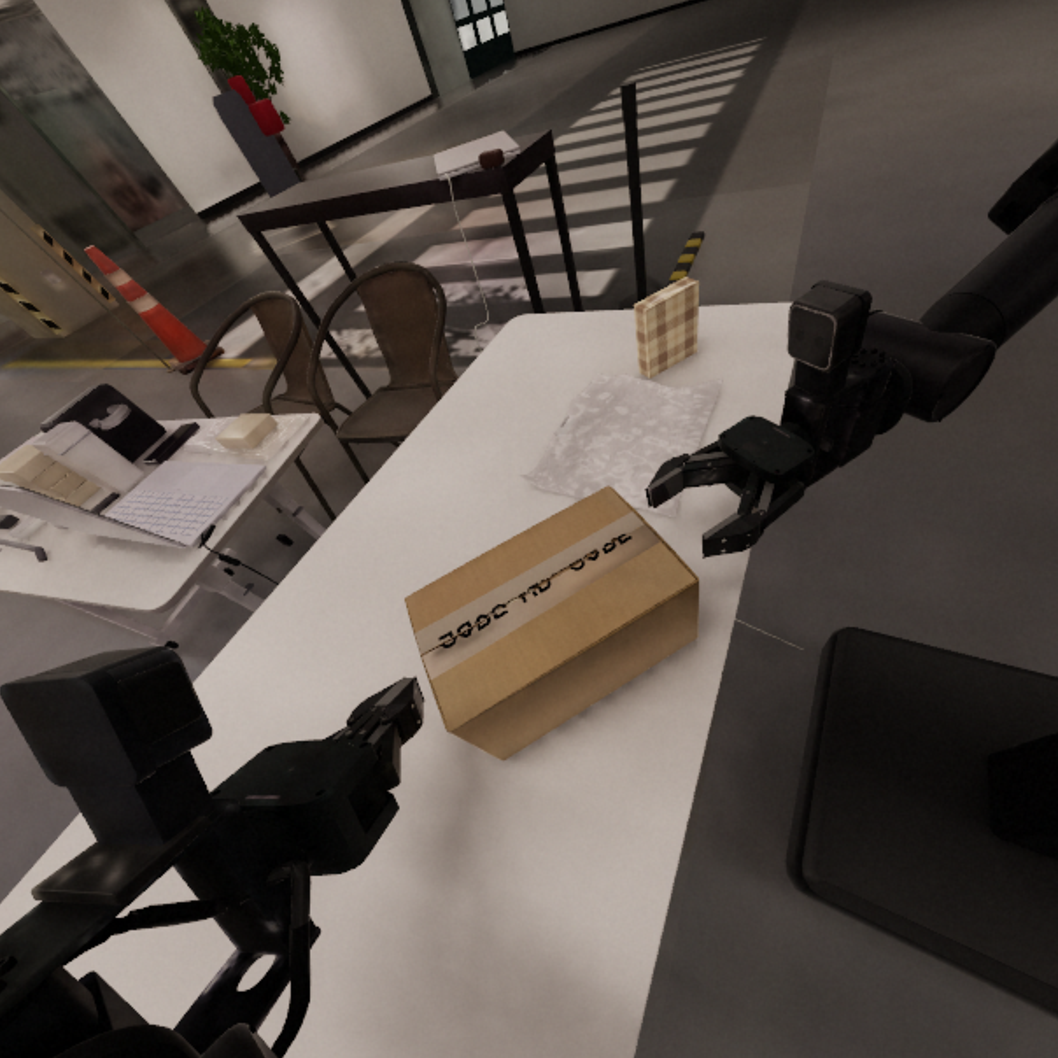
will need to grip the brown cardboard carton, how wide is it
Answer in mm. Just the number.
220
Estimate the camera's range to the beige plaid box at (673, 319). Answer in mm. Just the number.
602
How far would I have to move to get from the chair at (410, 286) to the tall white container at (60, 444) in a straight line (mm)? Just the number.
1107
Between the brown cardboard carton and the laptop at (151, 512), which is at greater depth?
laptop
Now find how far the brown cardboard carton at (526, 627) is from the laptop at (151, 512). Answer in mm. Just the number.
1142
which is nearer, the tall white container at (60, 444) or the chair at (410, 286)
tall white container
